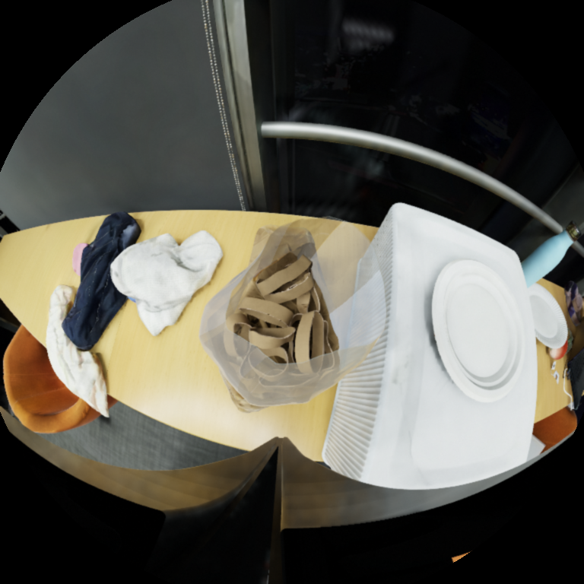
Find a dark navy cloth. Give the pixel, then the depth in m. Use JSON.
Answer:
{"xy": [90, 299], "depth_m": 0.323}

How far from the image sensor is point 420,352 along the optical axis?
179mm

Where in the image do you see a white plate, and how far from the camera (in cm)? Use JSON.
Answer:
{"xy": [468, 302], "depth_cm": 19.6}

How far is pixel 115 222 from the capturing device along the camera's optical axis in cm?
40.9

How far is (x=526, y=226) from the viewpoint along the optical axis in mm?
452

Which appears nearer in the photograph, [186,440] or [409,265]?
[409,265]

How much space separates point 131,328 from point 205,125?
420mm

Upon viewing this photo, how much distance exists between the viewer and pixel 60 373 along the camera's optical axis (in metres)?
0.281

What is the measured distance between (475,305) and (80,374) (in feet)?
2.165

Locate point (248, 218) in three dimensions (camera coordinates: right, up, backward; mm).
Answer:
(-95, 160, -449)

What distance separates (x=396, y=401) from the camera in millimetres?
158

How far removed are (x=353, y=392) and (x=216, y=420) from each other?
21.6 cm

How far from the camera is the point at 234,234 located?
0.430m

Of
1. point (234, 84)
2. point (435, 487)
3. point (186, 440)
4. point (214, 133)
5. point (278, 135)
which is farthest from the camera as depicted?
point (186, 440)

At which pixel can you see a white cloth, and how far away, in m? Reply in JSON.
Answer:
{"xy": [175, 271], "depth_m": 0.345}

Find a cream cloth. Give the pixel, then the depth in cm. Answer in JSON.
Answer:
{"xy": [71, 366], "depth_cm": 26.7}

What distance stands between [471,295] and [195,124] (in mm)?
526

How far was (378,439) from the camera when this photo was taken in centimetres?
14.4

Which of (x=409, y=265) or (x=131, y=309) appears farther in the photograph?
(x=131, y=309)

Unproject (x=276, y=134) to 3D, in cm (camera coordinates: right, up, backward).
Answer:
(-3.1, 31.0, -35.1)

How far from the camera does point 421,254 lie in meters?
0.225

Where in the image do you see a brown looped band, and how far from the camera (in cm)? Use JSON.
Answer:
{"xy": [302, 345], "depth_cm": 16.7}
